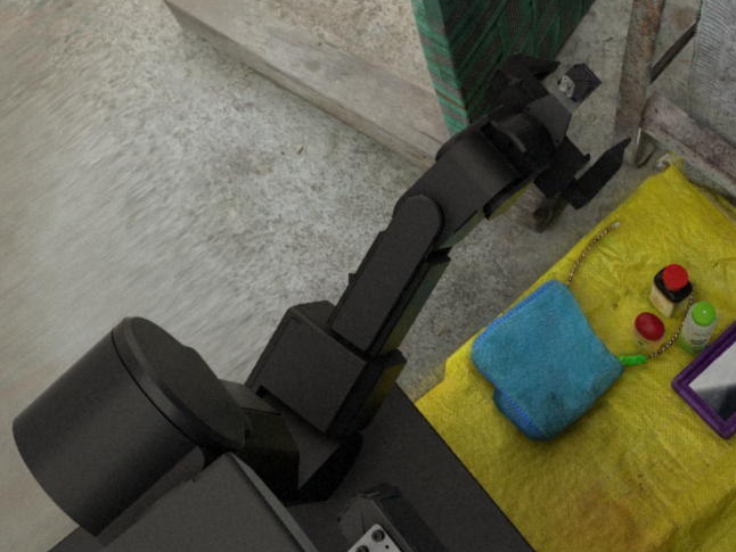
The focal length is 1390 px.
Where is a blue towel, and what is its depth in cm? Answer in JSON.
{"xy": [554, 359], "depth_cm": 158.7}
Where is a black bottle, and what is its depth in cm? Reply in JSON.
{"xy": [661, 299], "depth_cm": 159.1}
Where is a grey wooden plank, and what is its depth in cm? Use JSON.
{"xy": [328, 69], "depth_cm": 169.1}
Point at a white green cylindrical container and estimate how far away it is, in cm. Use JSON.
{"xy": [692, 335], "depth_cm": 154.1}
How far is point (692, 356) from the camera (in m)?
1.618
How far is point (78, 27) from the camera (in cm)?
183.3
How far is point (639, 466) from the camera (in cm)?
157.8
